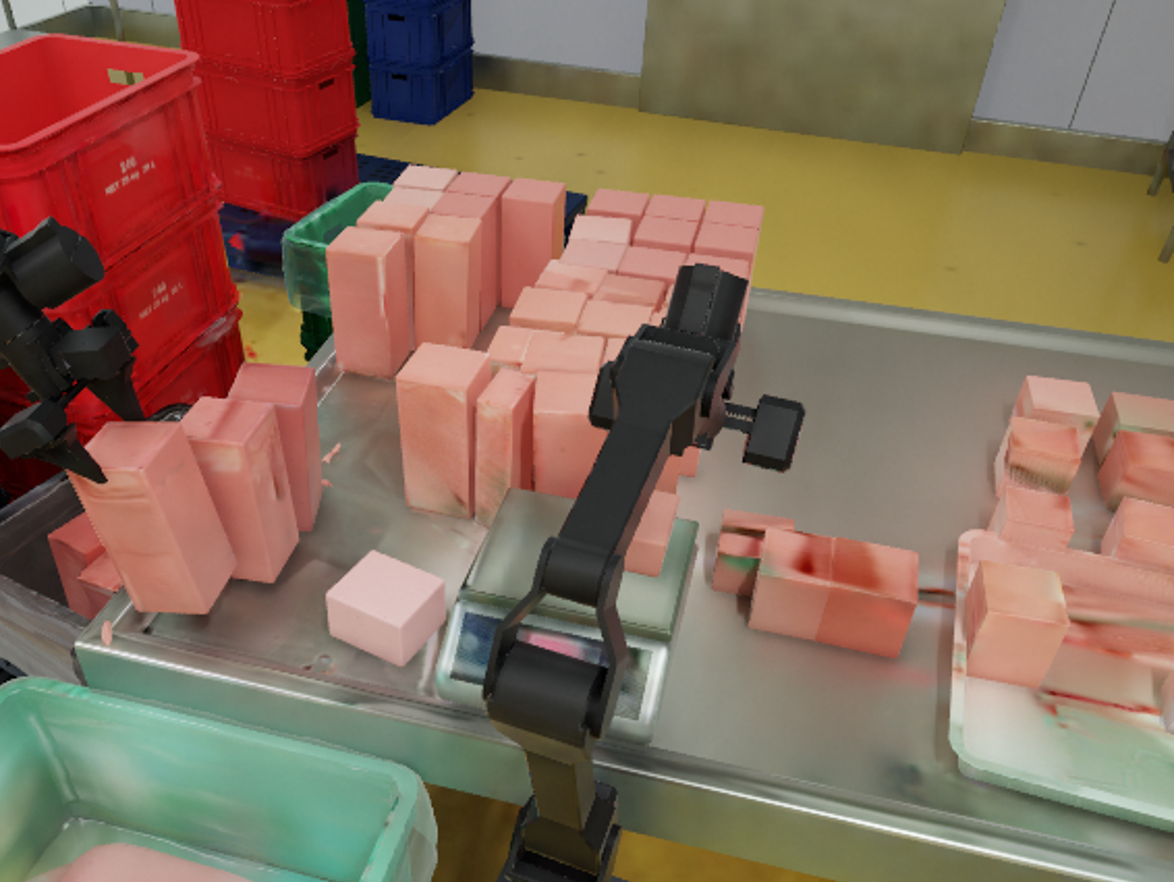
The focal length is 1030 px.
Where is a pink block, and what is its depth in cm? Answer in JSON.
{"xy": [179, 542], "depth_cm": 108.4}
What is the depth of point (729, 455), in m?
1.467
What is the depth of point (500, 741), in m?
1.051
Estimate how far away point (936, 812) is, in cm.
100.7
